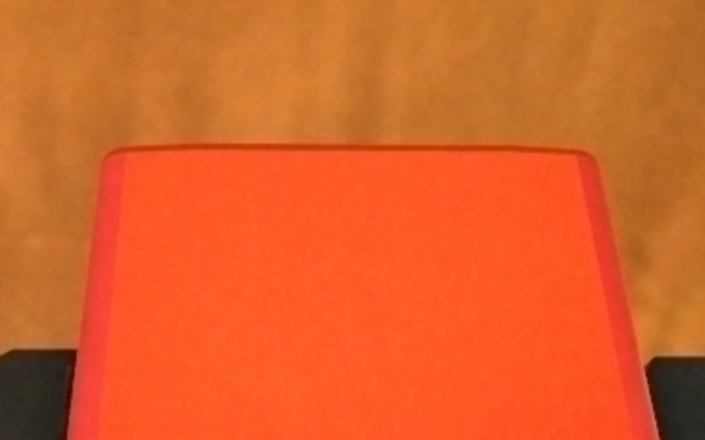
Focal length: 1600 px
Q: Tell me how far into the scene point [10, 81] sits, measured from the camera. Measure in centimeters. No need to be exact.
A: It's roughly 16 centimeters from the lens.
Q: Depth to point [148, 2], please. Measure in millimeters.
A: Around 159 millimeters.
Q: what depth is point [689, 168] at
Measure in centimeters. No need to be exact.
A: Estimated at 18 centimeters.
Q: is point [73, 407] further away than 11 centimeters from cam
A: No
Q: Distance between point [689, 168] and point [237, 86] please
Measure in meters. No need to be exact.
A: Around 0.05 meters.
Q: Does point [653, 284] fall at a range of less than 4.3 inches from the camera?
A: No
